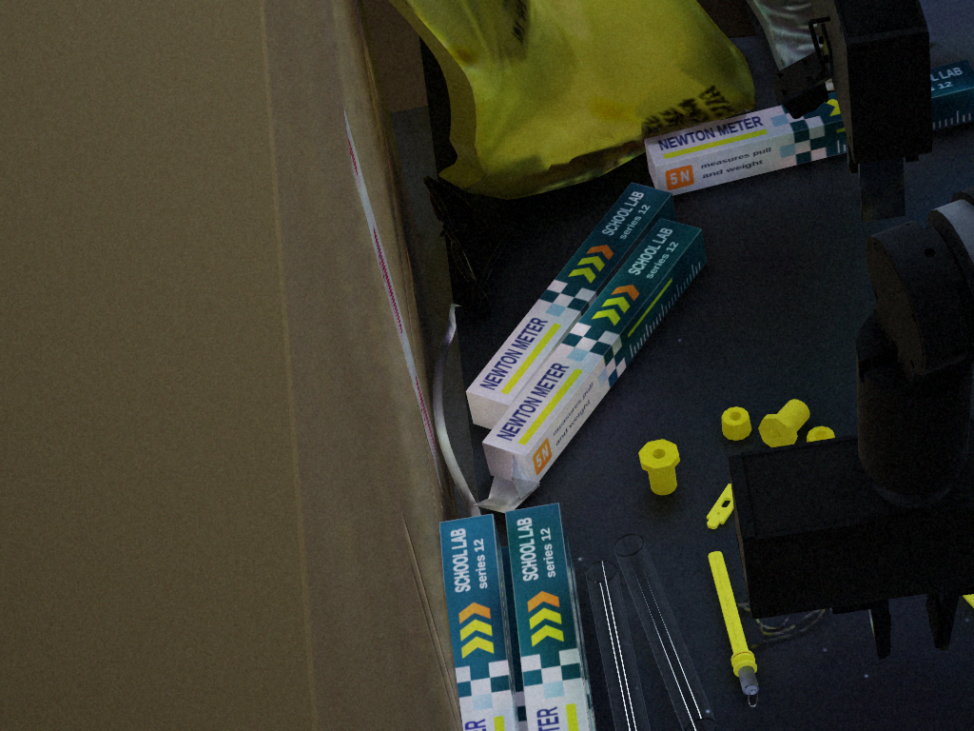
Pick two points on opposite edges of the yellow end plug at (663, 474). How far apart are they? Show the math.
Actual span ≈ 3.4 cm
Opposite edges: (654, 440), (669, 493)
Span in the image = √((669 - 654)² + (493 - 440)²) = 55 px
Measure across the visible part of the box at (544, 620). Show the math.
Actual span ≈ 3.3 cm
Opposite edges: (516, 624), (576, 616)
Span in the image = √((576 - 516)² + (624 - 616)²) = 61 px
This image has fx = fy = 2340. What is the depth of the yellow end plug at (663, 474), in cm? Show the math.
Depth = focal length · actual span / span in the image = 2340 · 3.4 / 55 = 144.7 cm
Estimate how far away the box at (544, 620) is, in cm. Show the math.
Depth = focal length · actual span / span in the image = 2340 · 3.3 / 61 = 126.6 cm
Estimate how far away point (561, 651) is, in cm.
126.6
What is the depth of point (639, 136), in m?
1.60
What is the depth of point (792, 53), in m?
1.65
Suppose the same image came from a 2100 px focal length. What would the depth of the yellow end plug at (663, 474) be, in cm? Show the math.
Depth = focal length · actual span / span in the image = 2100 · 3.4 / 55 = 129.8 cm
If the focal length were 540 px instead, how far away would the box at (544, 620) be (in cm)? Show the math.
Depth = focal length · actual span / span in the image = 540 · 3.3 / 61 = 29.2 cm
